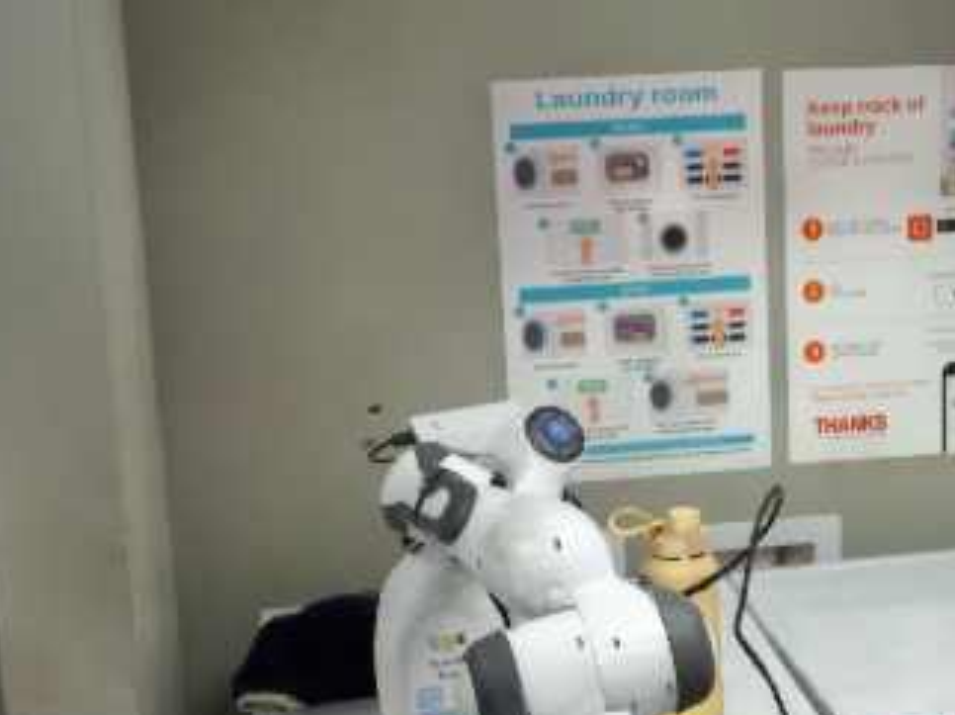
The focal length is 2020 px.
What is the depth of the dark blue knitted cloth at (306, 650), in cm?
251.5
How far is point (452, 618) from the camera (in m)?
2.32
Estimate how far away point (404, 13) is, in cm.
287.8
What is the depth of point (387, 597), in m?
2.34
